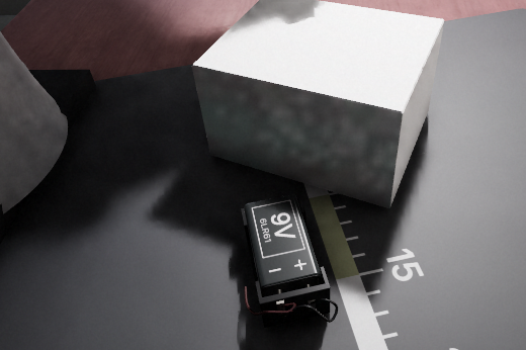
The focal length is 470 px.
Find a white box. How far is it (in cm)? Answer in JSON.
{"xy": [319, 93], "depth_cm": 21.3}
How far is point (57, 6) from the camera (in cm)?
44.5
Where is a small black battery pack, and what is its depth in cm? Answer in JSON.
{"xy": [282, 270], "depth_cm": 19.7}
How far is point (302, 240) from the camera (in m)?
0.208
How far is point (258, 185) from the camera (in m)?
0.260
